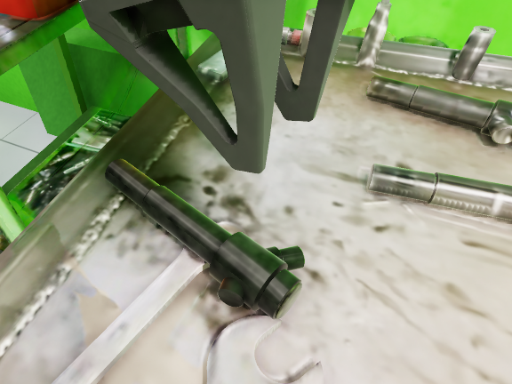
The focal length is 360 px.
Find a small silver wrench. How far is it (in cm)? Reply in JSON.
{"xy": [135, 325], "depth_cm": 20.7}
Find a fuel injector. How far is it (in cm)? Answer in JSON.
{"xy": [495, 202], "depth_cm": 24.6}
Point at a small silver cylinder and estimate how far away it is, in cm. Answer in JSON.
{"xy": [475, 41], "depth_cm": 36.3}
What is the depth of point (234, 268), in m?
0.20
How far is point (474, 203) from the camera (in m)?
0.25
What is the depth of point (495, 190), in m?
0.25
